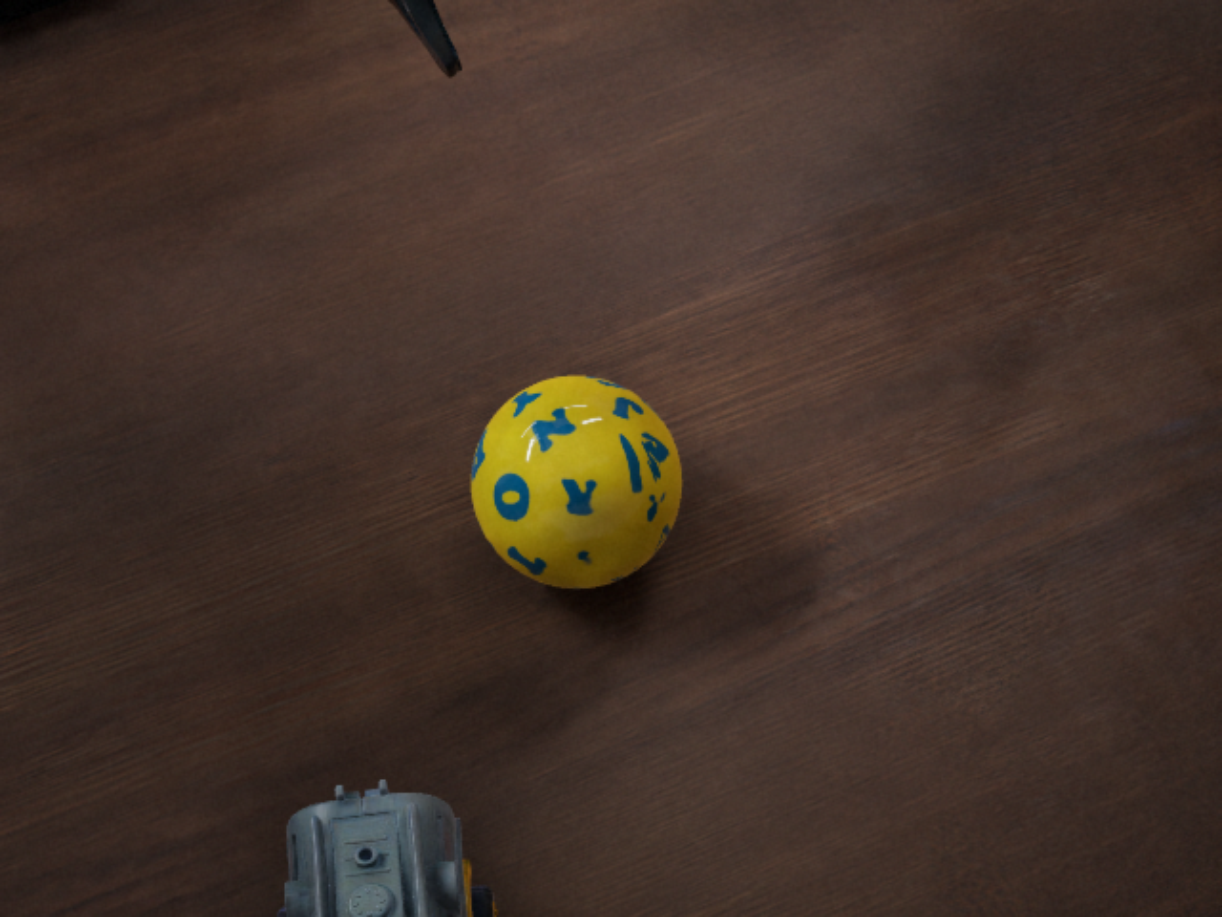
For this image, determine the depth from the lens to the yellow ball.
About 84.9 centimetres.
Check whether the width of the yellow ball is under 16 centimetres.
Yes.
